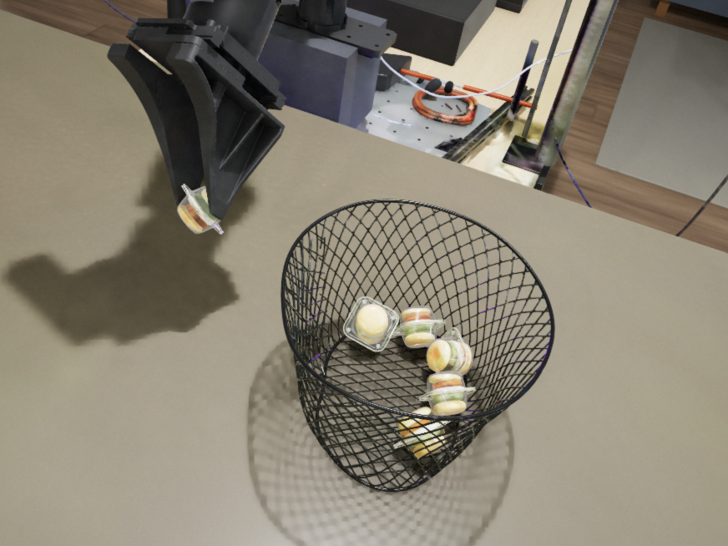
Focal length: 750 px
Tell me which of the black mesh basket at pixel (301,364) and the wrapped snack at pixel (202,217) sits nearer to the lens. That's the black mesh basket.
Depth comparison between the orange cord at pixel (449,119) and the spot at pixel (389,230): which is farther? That would be the orange cord at pixel (449,119).
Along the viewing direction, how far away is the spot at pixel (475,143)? 1.124 m from the camera.
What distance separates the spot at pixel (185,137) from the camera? 0.535 m or so.
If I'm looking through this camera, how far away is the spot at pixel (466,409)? Its depth is about 0.552 m.
